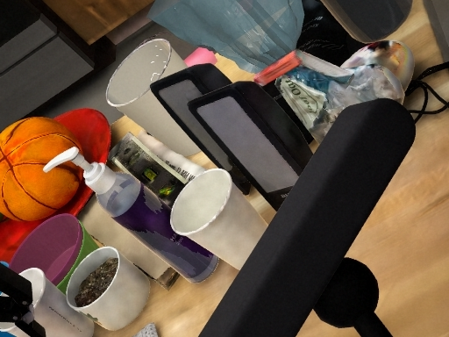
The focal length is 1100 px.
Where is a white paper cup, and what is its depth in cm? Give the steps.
Pixel: (226, 231)
Edge pixels: (201, 245), (237, 187)
Span in pixels = √((237 − 201)² + (245 − 187)²) = 68 px
Actual span ≈ 6.8 cm
Depth = focal length × actual span / span in pixels = 1100 × 6.8 / 68 = 110.0 cm
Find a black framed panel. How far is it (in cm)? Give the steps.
Pixel: (273, 142)
Edge pixels: (230, 158), (285, 112)
Span in pixels = √((285 − 230)² + (158 − 112)²) = 72 px
Actual span ≈ 7.2 cm
Depth = focal length × actual span / span in pixels = 1100 × 7.2 / 72 = 110.0 cm
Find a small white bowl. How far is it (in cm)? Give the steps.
Pixel: (125, 310)
Edge pixels: (89, 318), (128, 259)
Span in pixels = √((128 − 89)² + (318 − 259)²) = 71 px
Actual span ≈ 7.6 cm
Depth = focal length × actual span / span in pixels = 1100 × 7.6 / 71 = 117.7 cm
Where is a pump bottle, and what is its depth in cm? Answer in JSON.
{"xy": [128, 194], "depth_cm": 108.9}
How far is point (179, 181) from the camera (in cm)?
127.5
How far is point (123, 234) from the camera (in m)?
1.30
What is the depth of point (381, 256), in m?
1.02
